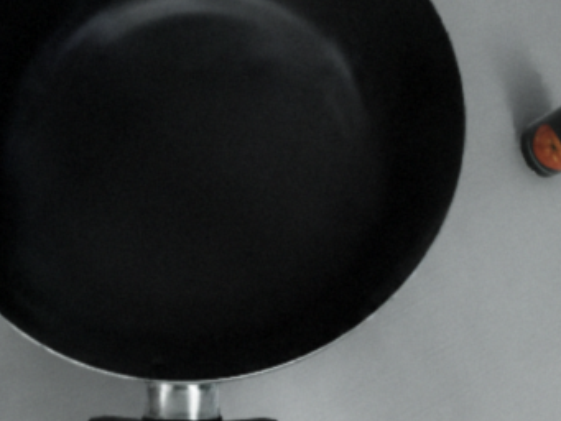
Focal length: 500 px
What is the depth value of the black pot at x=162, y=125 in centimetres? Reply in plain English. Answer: Close to 29.7 cm.
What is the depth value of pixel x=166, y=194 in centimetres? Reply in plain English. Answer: Close to 29.0 cm.
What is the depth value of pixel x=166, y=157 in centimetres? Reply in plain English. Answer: Close to 29.4 cm.
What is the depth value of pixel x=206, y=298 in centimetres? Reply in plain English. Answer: Close to 28.2 cm.
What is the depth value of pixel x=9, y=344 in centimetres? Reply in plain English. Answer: Close to 26.5 cm.
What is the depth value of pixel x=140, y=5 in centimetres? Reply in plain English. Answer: Close to 30.3 cm.
